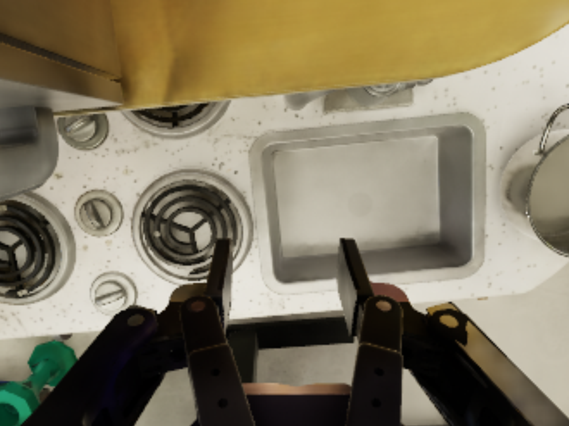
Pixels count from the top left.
more distant: the hob knob near (93, 209) or the spot at pixel (450, 340) = The hob knob near (93, 209).
depth of the spot at pixel (430, 190) = 19.8 inches.
the spot at pixel (45, 219) distance from viewpoint = 16.4 inches.
viewer distance to the spot at pixel (180, 380) = 43.2 inches.
the spot at pixel (242, 87) depth value = 6.8 inches.
the spot at pixel (525, 176) depth from viewpoint = 15.3 inches.
depth reading for the spot at pixel (0, 363) = 42.1 inches.
direct distance the spot at pixel (45, 219)–the hob knob near (93, 209) = 2.3 inches.
